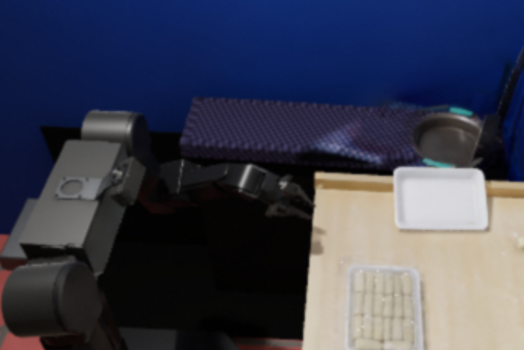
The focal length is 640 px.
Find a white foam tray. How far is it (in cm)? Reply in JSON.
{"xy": [419, 187], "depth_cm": 170.3}
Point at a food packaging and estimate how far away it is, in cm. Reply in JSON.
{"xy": [377, 304], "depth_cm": 145.4}
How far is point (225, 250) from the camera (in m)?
2.286
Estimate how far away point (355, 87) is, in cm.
201.3
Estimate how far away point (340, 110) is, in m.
2.039
